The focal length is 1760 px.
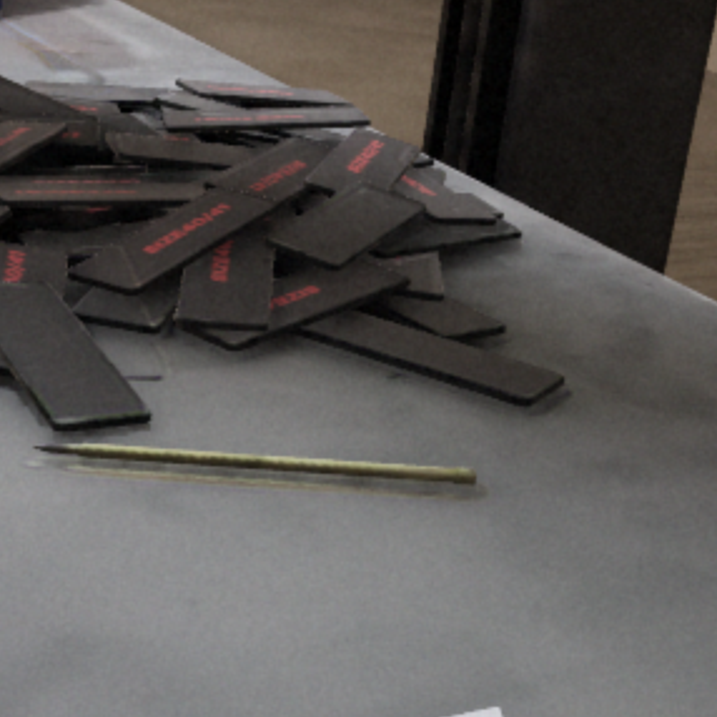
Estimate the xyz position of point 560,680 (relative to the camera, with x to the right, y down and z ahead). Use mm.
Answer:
(35, 56, 304)

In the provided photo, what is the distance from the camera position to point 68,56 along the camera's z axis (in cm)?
72.0

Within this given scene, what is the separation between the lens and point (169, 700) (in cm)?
28.2

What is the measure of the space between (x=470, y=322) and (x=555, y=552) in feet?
0.402

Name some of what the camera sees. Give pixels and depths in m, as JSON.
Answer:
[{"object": "thin gold stick", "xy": [382, 472], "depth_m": 0.368}, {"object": "black label", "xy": [204, 231], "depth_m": 0.475}]

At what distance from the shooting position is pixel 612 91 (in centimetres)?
88.2

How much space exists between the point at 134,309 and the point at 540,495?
0.400ft

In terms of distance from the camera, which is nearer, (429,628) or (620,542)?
(429,628)

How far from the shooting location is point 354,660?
0.988 ft

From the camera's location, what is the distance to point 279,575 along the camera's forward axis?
12.86 inches

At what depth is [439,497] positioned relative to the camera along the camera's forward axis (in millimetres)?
367

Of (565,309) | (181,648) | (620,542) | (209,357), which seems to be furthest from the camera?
(565,309)

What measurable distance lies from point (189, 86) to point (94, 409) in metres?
0.305

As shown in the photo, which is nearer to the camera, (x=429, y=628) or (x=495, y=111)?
(x=429, y=628)

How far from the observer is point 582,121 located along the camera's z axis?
88.4cm

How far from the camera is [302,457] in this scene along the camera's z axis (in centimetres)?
37.7

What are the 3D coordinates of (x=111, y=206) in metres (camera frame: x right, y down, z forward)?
(-0.068, -0.042, 0.485)

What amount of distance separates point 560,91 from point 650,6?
5.9 cm
